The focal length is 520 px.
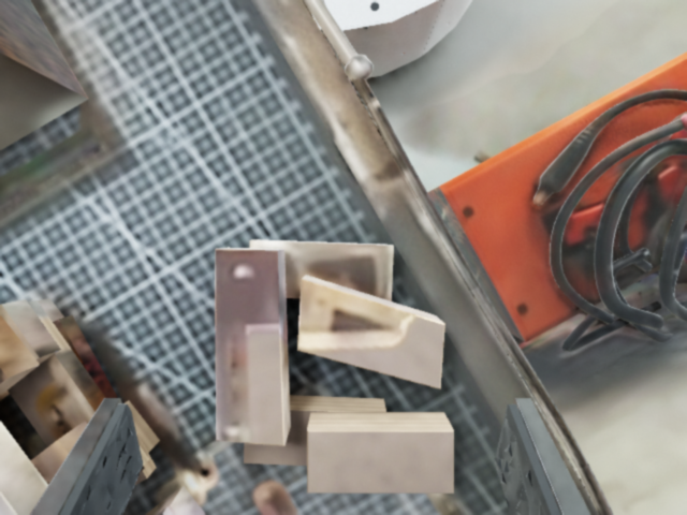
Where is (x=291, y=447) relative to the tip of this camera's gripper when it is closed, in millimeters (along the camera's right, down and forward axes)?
(-12, 22, 52)

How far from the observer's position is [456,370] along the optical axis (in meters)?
0.203

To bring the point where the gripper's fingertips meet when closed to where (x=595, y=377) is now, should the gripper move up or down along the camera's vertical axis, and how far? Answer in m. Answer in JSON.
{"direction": "down", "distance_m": 0.092}

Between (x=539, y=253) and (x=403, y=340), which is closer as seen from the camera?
(x=403, y=340)

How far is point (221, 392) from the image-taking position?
0.550ft

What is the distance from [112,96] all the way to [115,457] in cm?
13.8

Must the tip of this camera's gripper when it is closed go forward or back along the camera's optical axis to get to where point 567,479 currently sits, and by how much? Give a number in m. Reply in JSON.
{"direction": "back", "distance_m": 0.026}

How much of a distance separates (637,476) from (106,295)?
0.425 metres

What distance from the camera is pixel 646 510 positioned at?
38.3cm

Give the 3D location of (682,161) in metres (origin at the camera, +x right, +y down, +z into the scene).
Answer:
(0.383, -0.109, 0.590)

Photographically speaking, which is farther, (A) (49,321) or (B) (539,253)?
(B) (539,253)

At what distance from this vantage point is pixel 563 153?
1.877 feet

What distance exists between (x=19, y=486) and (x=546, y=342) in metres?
0.744

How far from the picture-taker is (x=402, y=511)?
205mm

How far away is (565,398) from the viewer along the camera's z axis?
0.594 meters

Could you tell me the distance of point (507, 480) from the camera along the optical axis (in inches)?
5.00

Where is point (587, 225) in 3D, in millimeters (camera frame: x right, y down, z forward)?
(278, -36, 594)

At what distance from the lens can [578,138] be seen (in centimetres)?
57.3

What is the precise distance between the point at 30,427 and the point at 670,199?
2.103ft

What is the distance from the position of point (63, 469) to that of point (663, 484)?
436mm

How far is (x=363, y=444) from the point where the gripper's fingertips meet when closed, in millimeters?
38

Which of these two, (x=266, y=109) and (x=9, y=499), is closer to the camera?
(x=9, y=499)

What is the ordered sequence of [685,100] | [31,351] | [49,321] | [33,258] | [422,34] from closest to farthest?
[31,351], [49,321], [33,258], [685,100], [422,34]

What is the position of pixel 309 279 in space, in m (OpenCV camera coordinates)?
(-0.011, 0.007, 0.172)

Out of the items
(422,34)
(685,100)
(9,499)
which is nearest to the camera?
(9,499)

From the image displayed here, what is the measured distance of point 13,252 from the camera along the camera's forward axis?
0.203 meters

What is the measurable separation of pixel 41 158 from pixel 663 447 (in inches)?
19.24
